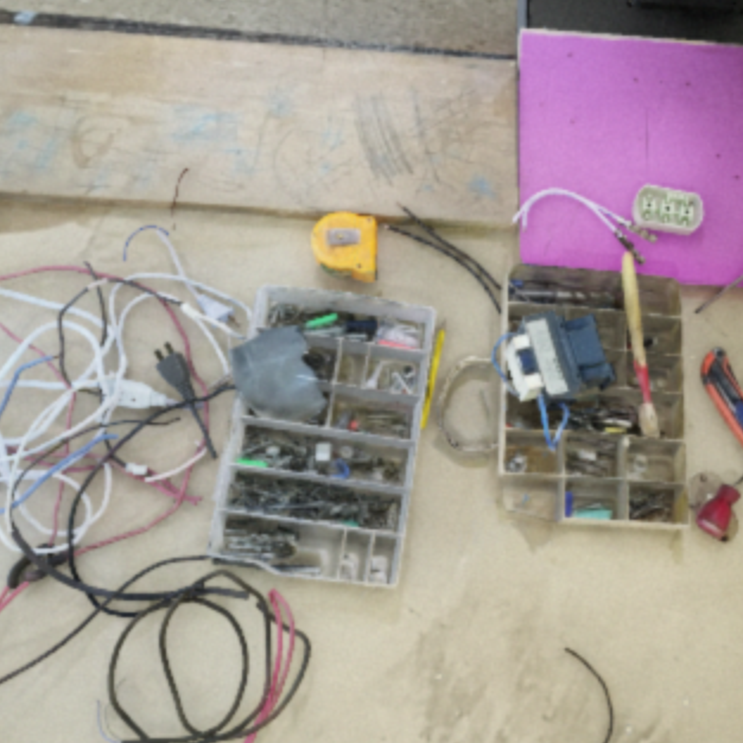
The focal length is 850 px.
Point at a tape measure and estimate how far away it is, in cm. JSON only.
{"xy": [335, 252], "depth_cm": 86.9}
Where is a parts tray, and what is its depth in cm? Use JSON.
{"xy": [312, 471], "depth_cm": 82.5}
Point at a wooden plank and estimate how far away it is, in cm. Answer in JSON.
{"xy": [105, 143], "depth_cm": 90.0}
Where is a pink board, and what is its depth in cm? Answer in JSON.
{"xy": [604, 119], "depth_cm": 94.5}
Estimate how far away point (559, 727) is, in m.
0.784
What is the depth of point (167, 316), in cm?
87.2
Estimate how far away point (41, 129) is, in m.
0.901
